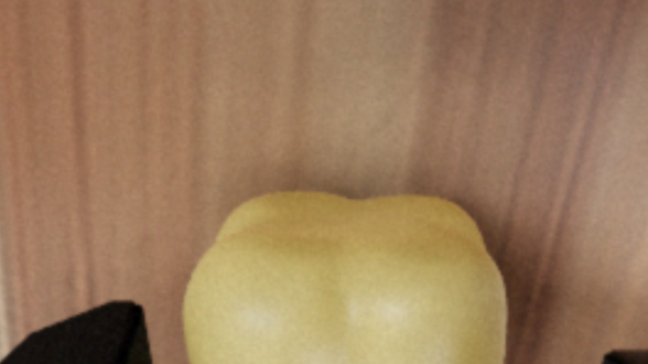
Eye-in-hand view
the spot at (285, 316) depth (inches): 2.6
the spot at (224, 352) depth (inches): 2.7
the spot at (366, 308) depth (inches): 2.7
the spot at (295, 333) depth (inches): 2.6
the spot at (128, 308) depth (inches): 3.0
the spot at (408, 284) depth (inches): 2.6
